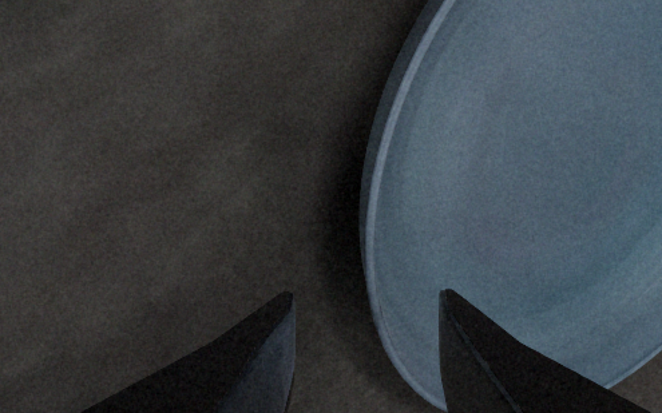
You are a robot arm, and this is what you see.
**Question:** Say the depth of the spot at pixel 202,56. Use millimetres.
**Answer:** 197 mm

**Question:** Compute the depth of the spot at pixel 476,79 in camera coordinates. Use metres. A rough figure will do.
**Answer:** 0.24 m

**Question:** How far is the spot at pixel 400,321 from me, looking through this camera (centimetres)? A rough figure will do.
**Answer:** 26 cm

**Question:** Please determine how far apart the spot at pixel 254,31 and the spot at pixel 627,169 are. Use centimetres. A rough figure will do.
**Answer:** 16 cm

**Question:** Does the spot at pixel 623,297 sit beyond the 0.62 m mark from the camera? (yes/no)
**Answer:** No

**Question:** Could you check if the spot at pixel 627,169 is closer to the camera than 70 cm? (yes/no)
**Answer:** Yes

